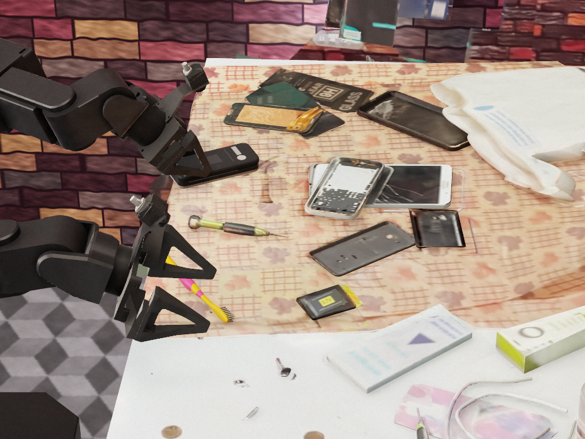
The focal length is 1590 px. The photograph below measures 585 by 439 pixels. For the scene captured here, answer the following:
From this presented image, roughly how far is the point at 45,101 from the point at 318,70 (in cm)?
55.5

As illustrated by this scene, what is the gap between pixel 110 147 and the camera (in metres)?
3.174

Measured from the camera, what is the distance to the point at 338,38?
3002mm

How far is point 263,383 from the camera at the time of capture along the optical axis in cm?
181.9

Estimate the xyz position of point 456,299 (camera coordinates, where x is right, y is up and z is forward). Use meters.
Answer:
(0.200, -0.097, 1.950)

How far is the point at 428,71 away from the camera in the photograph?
8.045 ft

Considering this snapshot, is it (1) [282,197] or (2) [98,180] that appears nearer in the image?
(1) [282,197]

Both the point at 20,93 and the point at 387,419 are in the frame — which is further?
the point at 20,93

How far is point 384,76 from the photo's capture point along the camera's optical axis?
244.2cm

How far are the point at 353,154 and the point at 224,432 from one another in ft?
2.013

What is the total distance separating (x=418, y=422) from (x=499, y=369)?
0.148 metres

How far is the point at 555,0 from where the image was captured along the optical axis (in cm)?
292.4

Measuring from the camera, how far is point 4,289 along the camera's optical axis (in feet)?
5.837

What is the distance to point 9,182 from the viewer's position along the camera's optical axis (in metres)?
3.239

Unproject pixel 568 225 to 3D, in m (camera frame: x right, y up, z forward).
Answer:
(0.358, -0.008, 2.077)

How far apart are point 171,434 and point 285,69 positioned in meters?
0.862

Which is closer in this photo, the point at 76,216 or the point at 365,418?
the point at 365,418
